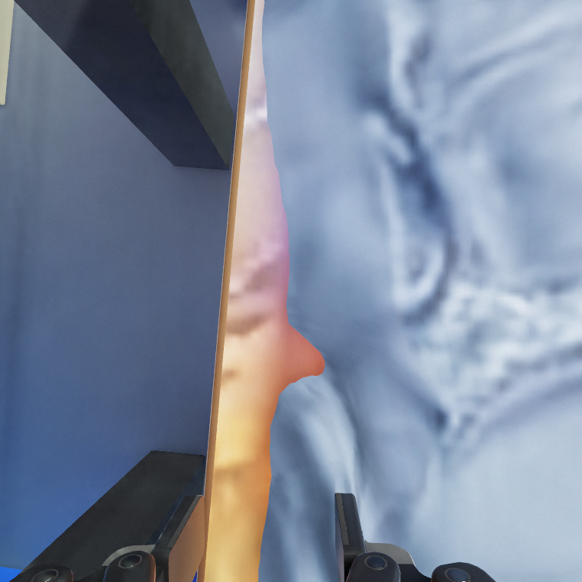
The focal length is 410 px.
Quick one: the point at (499, 522) nearer the lens than the point at (11, 575)?
=> Yes.
Is the point at (521, 247) or the point at (121, 29) the nearer one?
=> The point at (521, 247).
how far is the point at (521, 247) from the point at (11, 575) in real life
Measure in meters.
=> 1.267 metres.
Give me the range from the camera to the point at (312, 25). Measure in meters.
=> 0.159 metres.
Camera distance of the point at (474, 512), in meters?
=> 0.148 metres.
Would the point at (389, 31) be more than 0.07 metres from the camera in this shot?
=> Yes.
